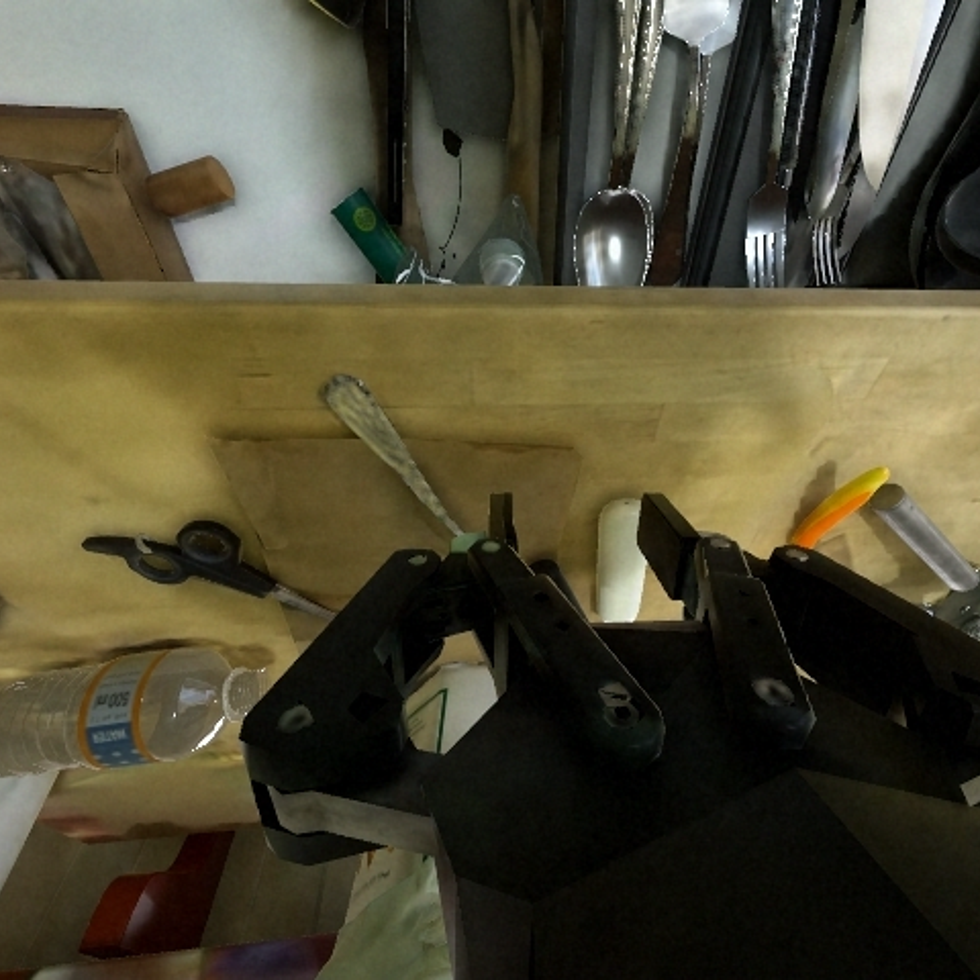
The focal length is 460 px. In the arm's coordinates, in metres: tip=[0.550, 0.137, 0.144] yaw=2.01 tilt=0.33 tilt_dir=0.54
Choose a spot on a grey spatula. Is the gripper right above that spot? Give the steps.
Grey spatula: pixel (460, 72)
Going straight down, the gripper lands at: (548, 419)
Gap right in the picture ≈ -0.039 m
Gap up in the picture ≈ 0.122 m
Picture right, in the arm's axes = (cos(yaw), sin(yaw)) = (cos(2.01), sin(2.01)) = (-0.425, 0.905)
Picture up, in the arm's axes = (-sin(yaw), cos(yaw)) = (-0.905, -0.425)
Move = gap right × picture right + gap up × picture up = -0.039 × (-0.425, 0.905) + 0.122 × (-0.905, -0.425) = (-0.094, -0.087) m
Target = tip + move = (0.550, 0.137) + (-0.094, -0.087) = (0.456, 0.050) m
Length of the move = √((-0.094)² + (-0.087)²) = 0.128 m
Lined up (within 0.02 m)? 0.128 ≥ 0.02, so no
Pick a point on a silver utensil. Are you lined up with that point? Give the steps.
Silver utensil: pixel (840, 109)
Going straight down, the gripper lands at: (548, 419)
Gap right in the picture ≈ 0.201 m
Gap up in the picture ≈ 0.119 m
Picture right, in the arm's axes = (cos(yaw), sin(yaw)) = (cos(2.01), sin(2.01)) = (-0.425, 0.905)
Picture up, in the arm's axes = (-sin(yaw), cos(yaw)) = (-0.905, -0.425)
Move = gap right × picture right + gap up × picture up = 0.201 × (-0.425, 0.905) + 0.119 × (-0.905, -0.425) = (-0.193, 0.131) m
Target = tip + move = (0.550, 0.137) + (-0.193, 0.131) = (0.357, 0.268) m
Length of the move = √((-0.193)² + 0.131²) = 0.233 m
Lined up (within 0.02 m)? 0.233 ≥ 0.02, so no
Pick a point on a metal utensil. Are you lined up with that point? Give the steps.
Metal utensil: pixel (648, 43)
Going straight down, the gripper lands at: (548, 419)
Gap right in the picture ≈ 0.068 m
Gap up in the picture ≈ 0.140 m
Picture right, in the arm's axes = (cos(yaw), sin(yaw)) = (cos(2.01), sin(2.01)) = (-0.425, 0.905)
Picture up, in the arm's axes = (-sin(yaw), cos(yaw)) = (-0.905, -0.425)
Move = gap right × picture right + gap up × picture up = 0.068 × (-0.425, 0.905) + 0.140 × (-0.905, -0.425) = (-0.156, 0.002) m
Target = tip + move = (0.550, 0.137) + (-0.156, 0.002) = (0.394, 0.139) m
Length of the move = √((-0.156)² + 0.002²) = 0.156 m
Lined up (within 0.02 m)? 0.156 ≥ 0.02, so no
